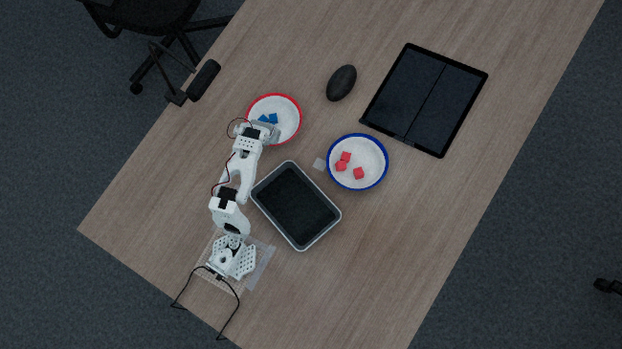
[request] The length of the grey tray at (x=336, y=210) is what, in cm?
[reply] 19.3 centimeters
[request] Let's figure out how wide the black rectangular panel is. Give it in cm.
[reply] 21.4 centimeters
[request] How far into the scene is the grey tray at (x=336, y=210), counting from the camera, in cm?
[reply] 103.2 centimeters
